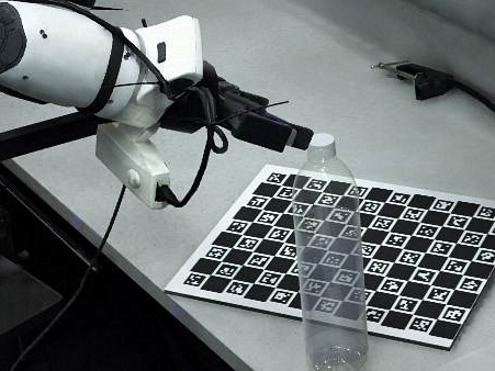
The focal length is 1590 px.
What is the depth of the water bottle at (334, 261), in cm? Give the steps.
Actual size ≈ 7.2 cm
Edge pixels: (297, 264), (363, 260)
Size in the image = √((363 - 297)² + (264 - 260)²) = 66 px
Distance from the camera = focal length × actual size / size in the image = 1590 × 7.2 / 66 = 173.5 cm
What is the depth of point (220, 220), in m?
2.117
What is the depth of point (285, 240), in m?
2.027
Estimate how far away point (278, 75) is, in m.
2.491
